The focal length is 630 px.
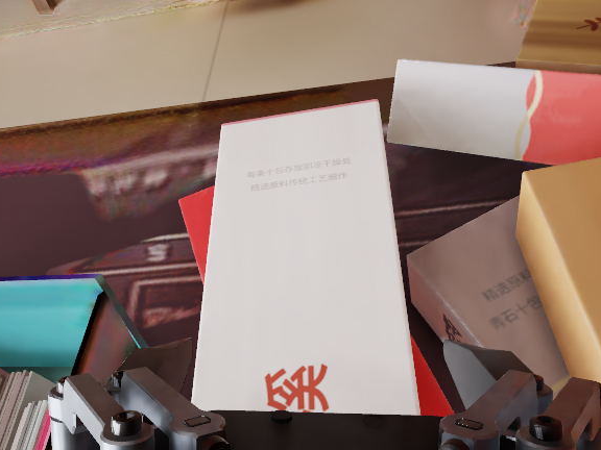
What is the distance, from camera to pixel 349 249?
28.6cm

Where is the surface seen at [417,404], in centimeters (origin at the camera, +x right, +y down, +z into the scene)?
(4.3, 6.7, 23.5)

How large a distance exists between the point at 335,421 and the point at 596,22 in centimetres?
38.1

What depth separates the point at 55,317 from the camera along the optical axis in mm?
346

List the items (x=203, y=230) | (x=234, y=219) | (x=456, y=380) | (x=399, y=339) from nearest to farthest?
(x=456, y=380), (x=399, y=339), (x=234, y=219), (x=203, y=230)

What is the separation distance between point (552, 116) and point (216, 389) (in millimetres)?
221

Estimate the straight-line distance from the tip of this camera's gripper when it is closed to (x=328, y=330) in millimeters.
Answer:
29

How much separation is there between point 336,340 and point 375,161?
3.98 inches

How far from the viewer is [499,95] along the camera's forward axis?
34.3 cm

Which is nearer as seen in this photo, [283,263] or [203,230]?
[283,263]

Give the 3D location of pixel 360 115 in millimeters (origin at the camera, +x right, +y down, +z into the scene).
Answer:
(32, -59, 341)

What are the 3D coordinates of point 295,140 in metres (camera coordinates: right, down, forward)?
(-0.003, -0.046, 0.339)

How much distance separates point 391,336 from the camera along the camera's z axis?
0.25 meters

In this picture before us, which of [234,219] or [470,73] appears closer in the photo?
[234,219]

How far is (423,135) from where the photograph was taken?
1.191ft

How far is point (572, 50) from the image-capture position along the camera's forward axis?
408mm

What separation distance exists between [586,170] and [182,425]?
9.14 inches

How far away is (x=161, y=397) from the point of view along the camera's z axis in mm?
132

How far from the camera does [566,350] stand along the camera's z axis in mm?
275

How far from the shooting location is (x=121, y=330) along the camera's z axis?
1.046ft

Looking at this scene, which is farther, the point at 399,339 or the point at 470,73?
the point at 470,73

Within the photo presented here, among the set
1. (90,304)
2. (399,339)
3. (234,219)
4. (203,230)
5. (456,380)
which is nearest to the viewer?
(456,380)

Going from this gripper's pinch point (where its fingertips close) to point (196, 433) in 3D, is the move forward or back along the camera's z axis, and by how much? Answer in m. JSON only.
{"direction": "back", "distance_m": 0.117}

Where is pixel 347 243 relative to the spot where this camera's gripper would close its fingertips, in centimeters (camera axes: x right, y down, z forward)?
(1.6, -3.5, 5.5)

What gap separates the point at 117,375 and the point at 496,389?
9.0 centimetres

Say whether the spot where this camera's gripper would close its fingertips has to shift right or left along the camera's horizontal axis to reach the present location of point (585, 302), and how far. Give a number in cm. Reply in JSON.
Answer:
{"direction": "right", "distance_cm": 10.3}

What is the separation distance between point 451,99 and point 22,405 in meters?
0.29
